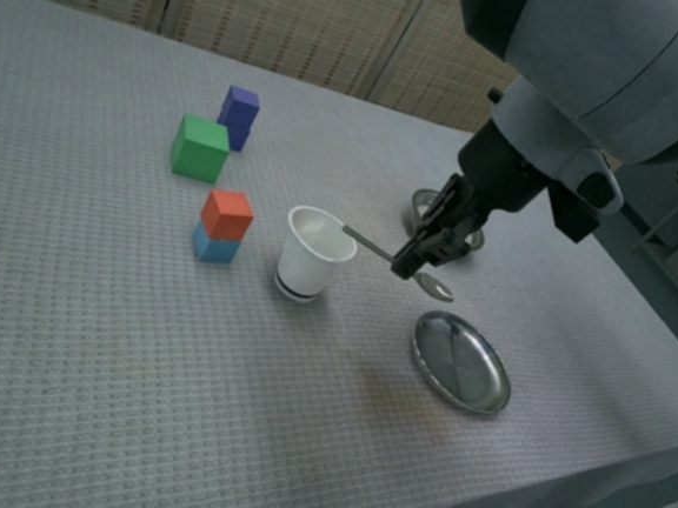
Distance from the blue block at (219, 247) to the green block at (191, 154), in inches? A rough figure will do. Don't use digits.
five inches

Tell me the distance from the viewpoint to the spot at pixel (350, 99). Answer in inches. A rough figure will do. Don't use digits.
forty-two inches

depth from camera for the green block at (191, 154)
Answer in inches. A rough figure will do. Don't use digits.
twenty-five inches

